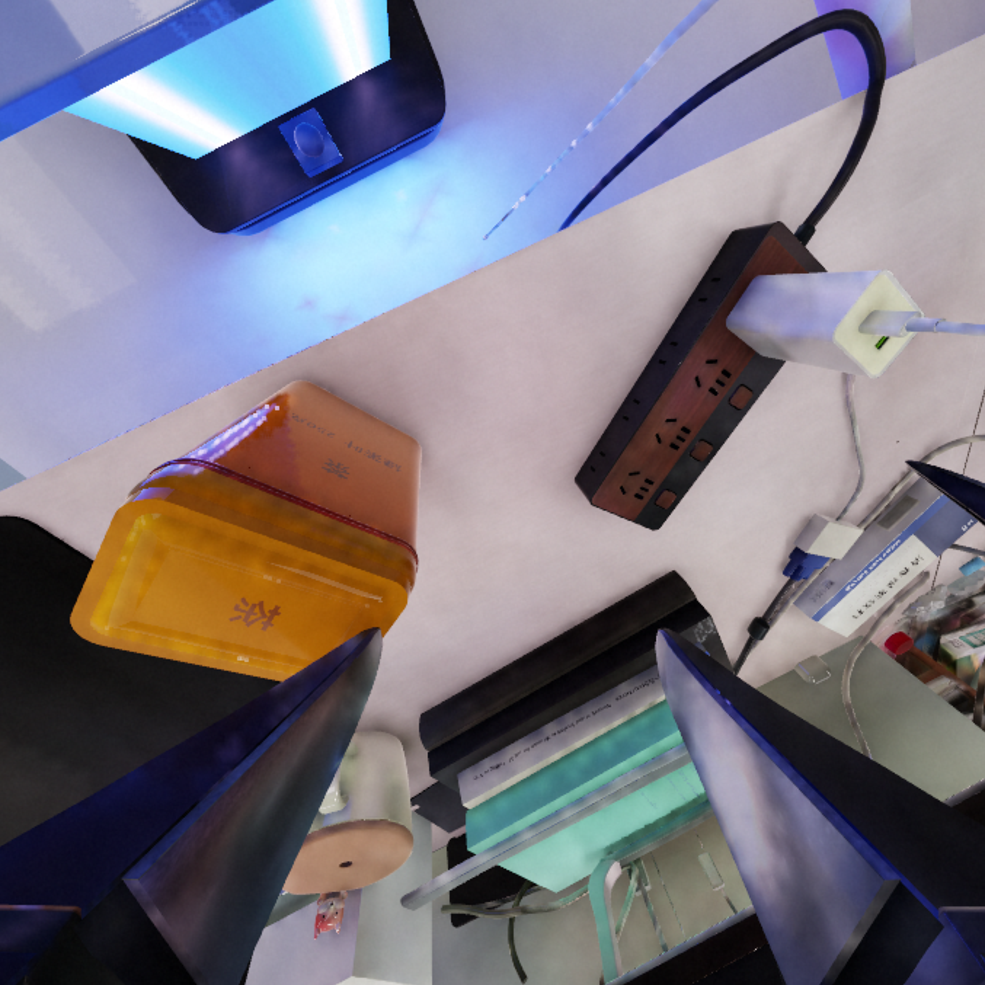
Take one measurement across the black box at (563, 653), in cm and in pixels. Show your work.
True span ≈ 28.2 cm
Endpoints: (419, 735), (688, 583)
Span in pixels = √((688 - 419)² + (735 - 583)²) = 309 px
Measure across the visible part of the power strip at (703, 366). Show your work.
True span ≈ 7.5 cm
Endpoints: (662, 339), (756, 400)
Span in pixels = √((756 - 662)² + (400 - 339)²) = 112 px
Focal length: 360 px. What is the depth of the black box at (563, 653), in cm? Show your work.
Distance = focal length · true span / span in pixels = 360 · 28.2 / 309 = 32.9 cm
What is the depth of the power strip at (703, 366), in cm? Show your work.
Distance = focal length · true span / span in pixels = 360 · 7.5 / 112 = 24.1 cm
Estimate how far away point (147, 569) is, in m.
0.10
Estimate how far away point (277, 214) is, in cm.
65.9
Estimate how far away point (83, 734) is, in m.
0.27
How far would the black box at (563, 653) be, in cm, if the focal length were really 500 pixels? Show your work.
Distance = focal length · true span / span in pixels = 500 · 28.2 / 309 = 45.6 cm
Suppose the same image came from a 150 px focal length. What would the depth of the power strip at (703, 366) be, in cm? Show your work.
Distance = focal length · true span / span in pixels = 150 · 7.5 / 112 = 10.0 cm
